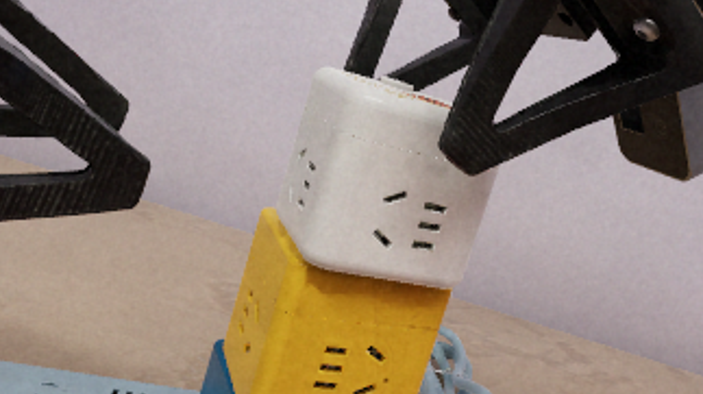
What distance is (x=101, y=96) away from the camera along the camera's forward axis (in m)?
0.279

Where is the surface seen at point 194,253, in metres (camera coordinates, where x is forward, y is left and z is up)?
(0.684, 0.139, -0.050)

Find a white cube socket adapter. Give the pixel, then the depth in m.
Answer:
[423, 207], 0.228 m

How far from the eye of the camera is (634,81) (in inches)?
7.71

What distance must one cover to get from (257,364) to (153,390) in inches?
6.07

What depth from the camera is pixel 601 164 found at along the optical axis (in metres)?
0.732

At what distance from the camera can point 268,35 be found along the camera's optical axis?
2.506 feet

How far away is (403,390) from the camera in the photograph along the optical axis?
0.843ft

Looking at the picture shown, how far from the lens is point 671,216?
0.730 meters

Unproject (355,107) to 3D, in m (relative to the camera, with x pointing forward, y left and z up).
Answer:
(0.216, -0.002, 0.026)

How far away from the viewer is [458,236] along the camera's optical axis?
0.771 feet

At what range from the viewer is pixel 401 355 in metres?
0.253
